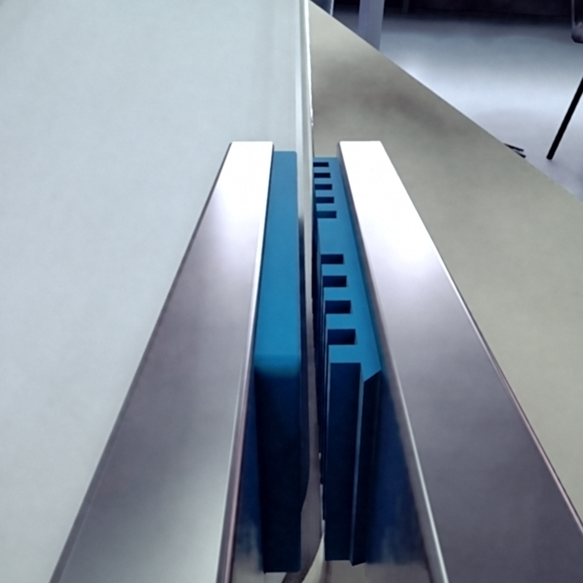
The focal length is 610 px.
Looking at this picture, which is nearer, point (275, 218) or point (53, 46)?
point (275, 218)

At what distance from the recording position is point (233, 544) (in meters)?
0.03

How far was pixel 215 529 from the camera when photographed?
27 mm

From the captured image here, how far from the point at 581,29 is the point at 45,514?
1647mm

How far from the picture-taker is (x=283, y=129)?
12.3 centimetres

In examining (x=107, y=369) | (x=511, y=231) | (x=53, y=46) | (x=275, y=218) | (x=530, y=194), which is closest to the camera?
(x=275, y=218)

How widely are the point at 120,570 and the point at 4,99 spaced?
0.14 meters

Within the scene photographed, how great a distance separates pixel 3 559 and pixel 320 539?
3.4cm

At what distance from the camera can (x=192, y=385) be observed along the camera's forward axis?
36 mm

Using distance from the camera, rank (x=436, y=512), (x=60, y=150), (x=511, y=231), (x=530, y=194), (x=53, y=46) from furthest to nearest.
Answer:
(x=530, y=194) → (x=511, y=231) → (x=53, y=46) → (x=60, y=150) → (x=436, y=512)

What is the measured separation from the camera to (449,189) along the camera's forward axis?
10.38 inches

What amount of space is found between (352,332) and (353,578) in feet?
0.37

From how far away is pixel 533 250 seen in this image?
0.23 meters

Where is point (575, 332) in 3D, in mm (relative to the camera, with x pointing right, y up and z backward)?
(93, -13, -198)

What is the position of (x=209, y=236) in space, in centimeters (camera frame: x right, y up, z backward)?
(-0.7, 0.5, -5.4)

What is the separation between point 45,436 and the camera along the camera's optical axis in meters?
0.08

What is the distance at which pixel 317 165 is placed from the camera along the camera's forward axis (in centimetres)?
7.7

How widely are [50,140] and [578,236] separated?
198 millimetres

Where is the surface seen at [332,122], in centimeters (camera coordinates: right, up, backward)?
(2.1, 8.7, -31.2)

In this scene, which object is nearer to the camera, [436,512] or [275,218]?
[436,512]

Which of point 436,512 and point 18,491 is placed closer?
point 436,512

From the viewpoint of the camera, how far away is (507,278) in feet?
0.72
